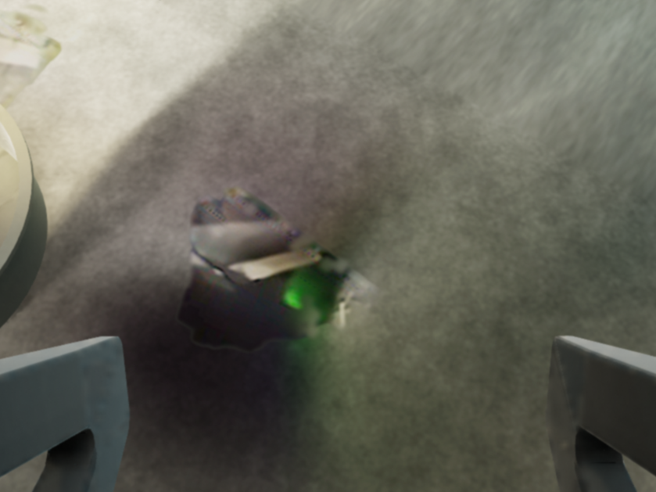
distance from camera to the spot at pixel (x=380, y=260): 42.2 inches.
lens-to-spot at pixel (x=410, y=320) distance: 40.7 inches.
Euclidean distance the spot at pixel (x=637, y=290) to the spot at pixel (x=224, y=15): 29.0 inches.
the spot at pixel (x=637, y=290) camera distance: 41.1 inches.
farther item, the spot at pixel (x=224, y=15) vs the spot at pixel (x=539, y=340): The spot at pixel (x=224, y=15).
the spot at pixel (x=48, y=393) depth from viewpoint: 3.5 inches.
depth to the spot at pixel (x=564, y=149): 44.9 inches.
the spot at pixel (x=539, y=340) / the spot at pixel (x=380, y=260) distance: 9.0 inches.
